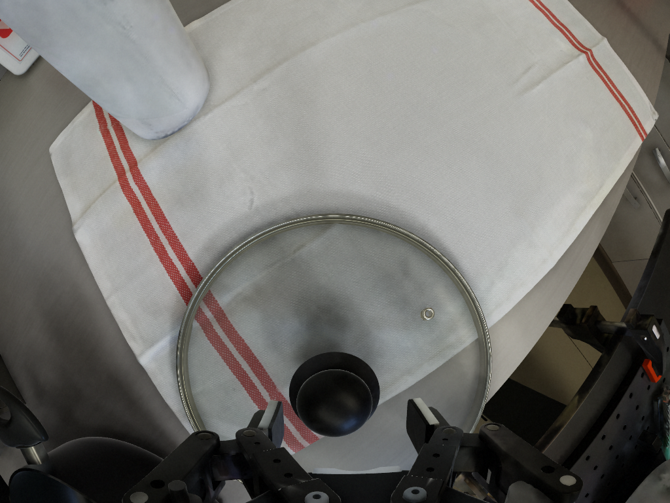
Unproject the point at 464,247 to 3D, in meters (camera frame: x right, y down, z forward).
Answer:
(0.102, -0.003, 0.238)

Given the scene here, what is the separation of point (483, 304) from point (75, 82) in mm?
342

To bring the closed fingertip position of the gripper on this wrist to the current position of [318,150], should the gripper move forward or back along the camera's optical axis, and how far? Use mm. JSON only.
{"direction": "forward", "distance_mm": 82}

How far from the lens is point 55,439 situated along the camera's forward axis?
222 millimetres

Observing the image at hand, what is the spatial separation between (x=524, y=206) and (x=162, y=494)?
0.30m

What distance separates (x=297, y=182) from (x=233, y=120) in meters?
0.08

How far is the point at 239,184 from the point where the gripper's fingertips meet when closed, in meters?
0.18

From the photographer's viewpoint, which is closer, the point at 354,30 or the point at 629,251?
the point at 354,30

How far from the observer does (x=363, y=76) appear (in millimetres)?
251

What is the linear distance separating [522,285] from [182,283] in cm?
27.9

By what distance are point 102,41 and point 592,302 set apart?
5.403 feet

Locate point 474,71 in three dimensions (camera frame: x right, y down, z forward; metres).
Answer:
(0.134, -0.172, 0.253)

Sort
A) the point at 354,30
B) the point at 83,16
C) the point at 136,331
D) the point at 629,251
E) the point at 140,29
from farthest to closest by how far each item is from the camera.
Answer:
the point at 629,251, the point at 354,30, the point at 136,331, the point at 140,29, the point at 83,16

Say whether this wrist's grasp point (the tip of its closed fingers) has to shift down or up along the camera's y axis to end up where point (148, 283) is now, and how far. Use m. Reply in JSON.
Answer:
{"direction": "up", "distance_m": 0.062}

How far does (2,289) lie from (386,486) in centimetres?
45.0

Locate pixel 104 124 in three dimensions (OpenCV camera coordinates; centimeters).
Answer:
(-23.5, -13.0, 24.9)

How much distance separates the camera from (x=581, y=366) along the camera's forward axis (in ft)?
3.51

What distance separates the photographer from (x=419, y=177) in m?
0.24

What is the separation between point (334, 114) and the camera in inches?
9.76

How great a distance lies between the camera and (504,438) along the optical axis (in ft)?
0.32

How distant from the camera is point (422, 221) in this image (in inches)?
9.46

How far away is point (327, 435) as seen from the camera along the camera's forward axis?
0.571 ft

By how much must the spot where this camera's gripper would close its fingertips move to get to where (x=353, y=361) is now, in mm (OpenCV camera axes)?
(6, -18, 34)

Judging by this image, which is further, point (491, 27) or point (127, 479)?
point (491, 27)

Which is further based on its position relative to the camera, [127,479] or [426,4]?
[426,4]

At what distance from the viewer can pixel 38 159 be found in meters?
0.25

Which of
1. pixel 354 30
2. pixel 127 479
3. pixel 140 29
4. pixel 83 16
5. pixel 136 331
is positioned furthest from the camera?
pixel 354 30
